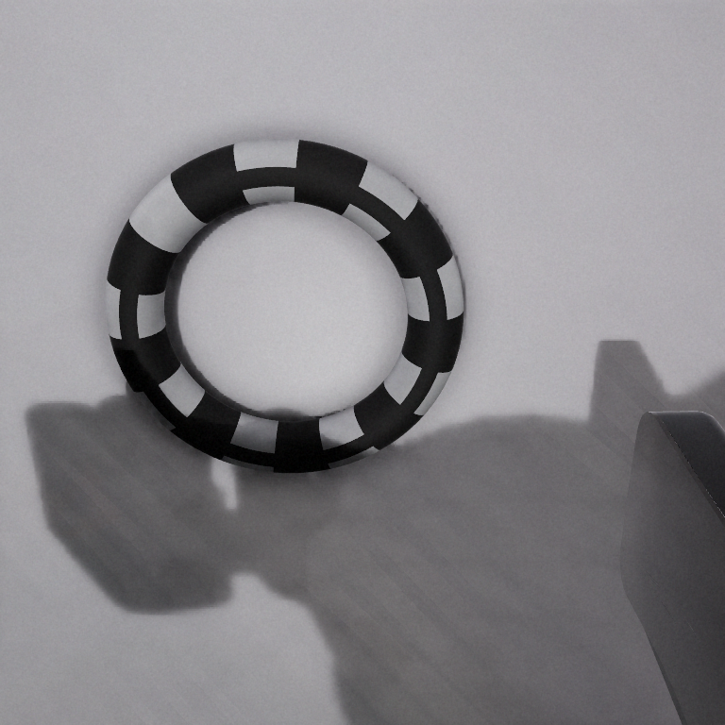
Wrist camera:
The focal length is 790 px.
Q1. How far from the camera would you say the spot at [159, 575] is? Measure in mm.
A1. The spot at [159, 575] sits about 166 millimetres away.

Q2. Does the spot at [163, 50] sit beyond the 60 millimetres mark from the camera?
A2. yes

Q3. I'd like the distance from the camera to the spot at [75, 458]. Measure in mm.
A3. Around 153 millimetres.

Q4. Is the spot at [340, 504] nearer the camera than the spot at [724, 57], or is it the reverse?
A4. Pretty sure it's the spot at [724, 57].

